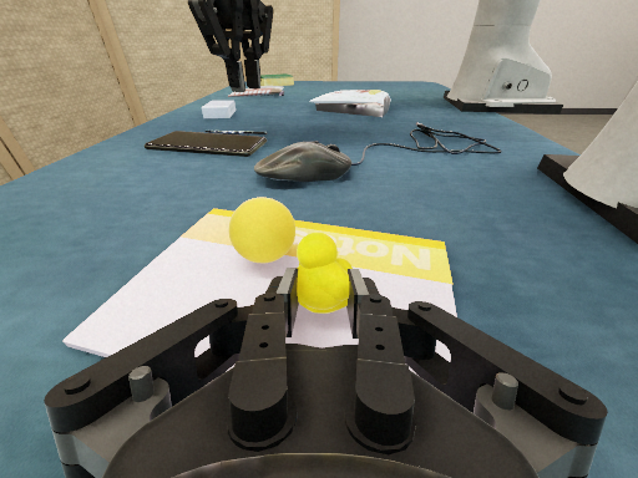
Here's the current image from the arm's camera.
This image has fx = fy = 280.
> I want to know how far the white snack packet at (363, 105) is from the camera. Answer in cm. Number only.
57.7
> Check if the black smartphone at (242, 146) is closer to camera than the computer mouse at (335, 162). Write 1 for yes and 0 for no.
0
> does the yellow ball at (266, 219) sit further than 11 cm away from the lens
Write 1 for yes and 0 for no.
1
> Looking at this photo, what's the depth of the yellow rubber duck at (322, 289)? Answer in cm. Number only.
14.3
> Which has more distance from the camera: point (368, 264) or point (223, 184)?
point (223, 184)
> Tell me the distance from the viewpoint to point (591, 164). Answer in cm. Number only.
26.5
